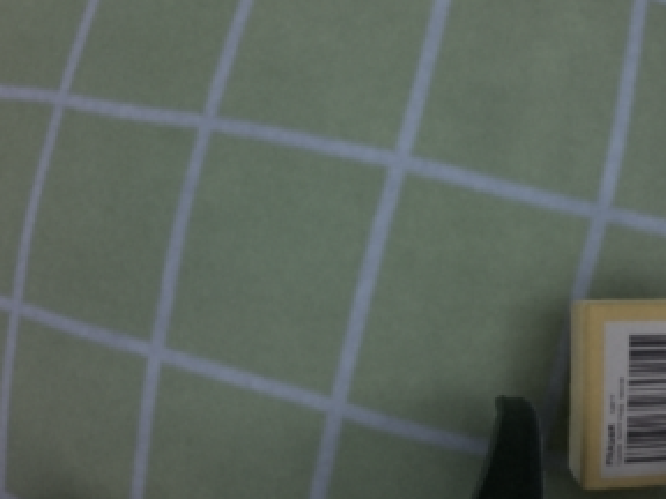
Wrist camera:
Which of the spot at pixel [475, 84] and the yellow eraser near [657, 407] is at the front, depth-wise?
the yellow eraser near [657, 407]
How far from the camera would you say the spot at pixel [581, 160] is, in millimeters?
108 millimeters
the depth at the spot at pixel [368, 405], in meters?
0.113 meters
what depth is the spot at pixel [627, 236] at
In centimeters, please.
10.5 centimeters
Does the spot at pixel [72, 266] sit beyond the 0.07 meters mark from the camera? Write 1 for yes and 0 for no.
1
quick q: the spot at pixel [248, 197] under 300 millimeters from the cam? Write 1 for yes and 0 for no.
1
